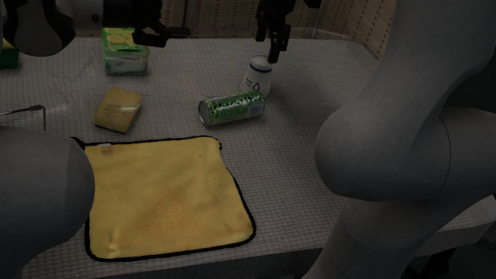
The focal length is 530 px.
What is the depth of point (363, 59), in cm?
149.8
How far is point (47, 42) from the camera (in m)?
0.74
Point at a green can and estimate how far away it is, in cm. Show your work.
Position in the image: (216, 108)
Endpoints: (198, 113), (264, 101)
Span in the image = √((264 - 198)² + (113 - 101)²) = 67 px
Real span ≈ 14.9 cm
Distance from the camera = focal length × real span / span in the image = 530 × 14.9 / 67 = 117.9 cm
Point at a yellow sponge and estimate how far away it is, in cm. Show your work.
Position in the image: (125, 108)
Endpoints: (102, 102), (133, 118)
Span in the image = √((133 - 102)² + (118 - 102)²) = 35 px
Real span ≈ 7.3 cm
Distance from the camera = focal length × real span / span in the image = 530 × 7.3 / 35 = 110.5 cm
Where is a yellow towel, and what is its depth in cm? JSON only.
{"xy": [173, 199], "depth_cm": 95.1}
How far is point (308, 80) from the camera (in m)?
1.35
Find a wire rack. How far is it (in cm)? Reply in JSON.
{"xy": [39, 106], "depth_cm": 87.0}
